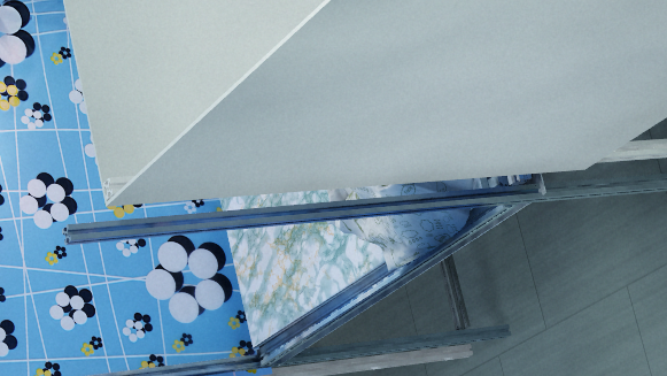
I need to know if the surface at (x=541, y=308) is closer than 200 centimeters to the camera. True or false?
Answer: false
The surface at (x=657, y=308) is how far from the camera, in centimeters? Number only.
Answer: 509
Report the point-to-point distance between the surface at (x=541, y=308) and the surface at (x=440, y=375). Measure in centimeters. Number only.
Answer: 54
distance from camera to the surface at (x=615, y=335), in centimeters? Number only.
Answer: 524
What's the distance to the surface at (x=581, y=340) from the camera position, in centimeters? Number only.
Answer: 536
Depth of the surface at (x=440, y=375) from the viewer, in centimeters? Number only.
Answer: 594
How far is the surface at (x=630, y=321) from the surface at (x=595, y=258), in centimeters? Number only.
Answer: 20
